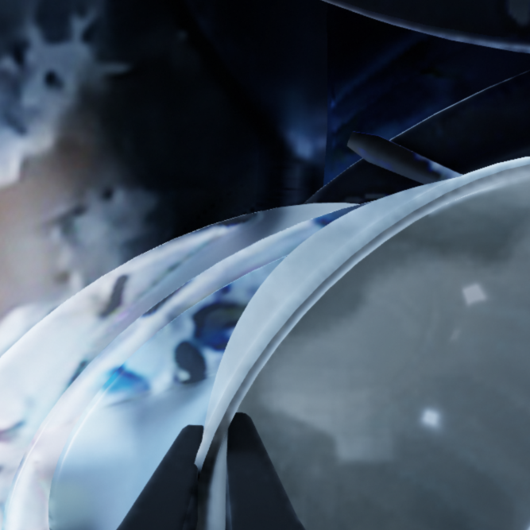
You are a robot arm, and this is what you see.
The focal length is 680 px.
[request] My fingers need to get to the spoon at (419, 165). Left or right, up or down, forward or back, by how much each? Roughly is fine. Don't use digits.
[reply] six centimetres to the right, zero centimetres up, twelve centimetres forward
